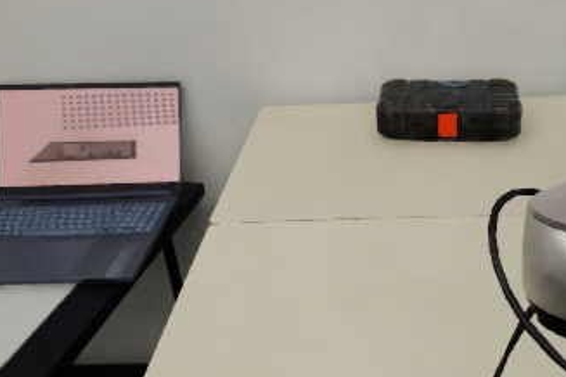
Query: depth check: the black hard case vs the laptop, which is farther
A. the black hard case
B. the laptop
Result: B. the laptop
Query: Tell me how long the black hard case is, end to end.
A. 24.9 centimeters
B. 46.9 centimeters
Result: A. 24.9 centimeters
